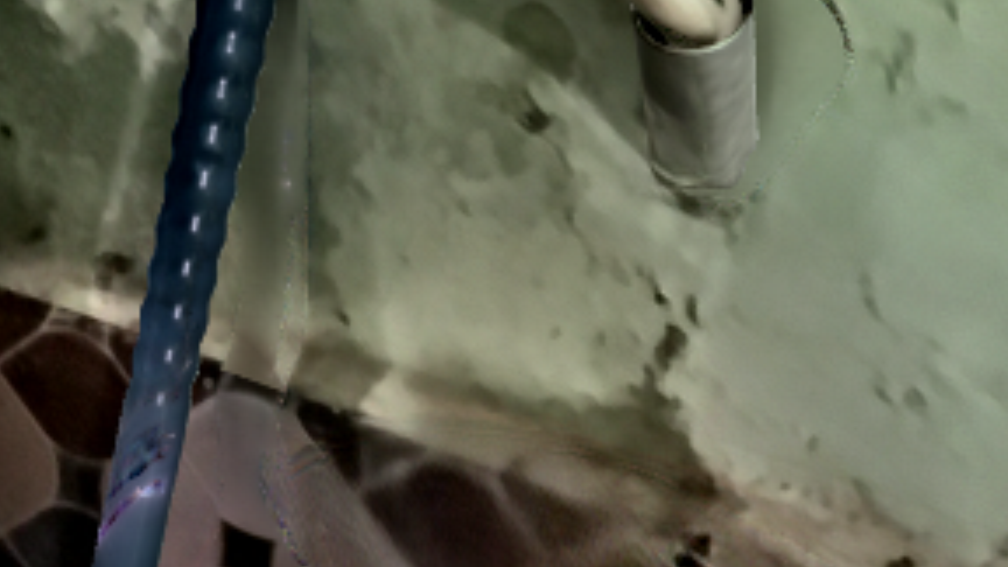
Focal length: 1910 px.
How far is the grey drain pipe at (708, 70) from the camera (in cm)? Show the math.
Real size ~ 3.9 cm
Edges: (640, 75), (755, 67)
Apparent size = sqrt((755 - 640)**2 + (75 - 67)**2) = 115 px
Depth = focal length * real size / apparent size = 1910 * 3.9 / 115 = 64.8 cm
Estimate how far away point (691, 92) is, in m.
0.639
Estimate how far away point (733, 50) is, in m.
0.623
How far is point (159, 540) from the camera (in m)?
0.773
